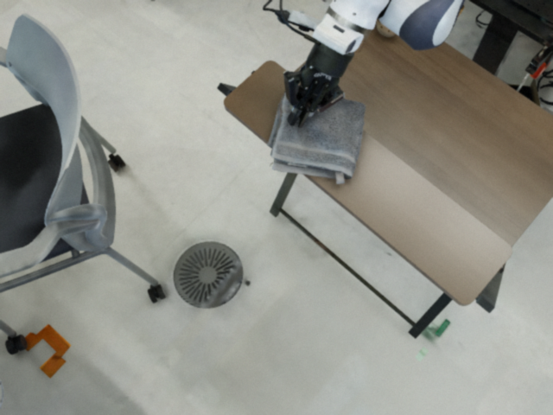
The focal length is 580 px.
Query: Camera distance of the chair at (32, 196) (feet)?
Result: roughly 5.0 feet
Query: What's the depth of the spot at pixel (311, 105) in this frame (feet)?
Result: roughly 3.7 feet
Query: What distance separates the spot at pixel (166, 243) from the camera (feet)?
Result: roughly 6.5 feet
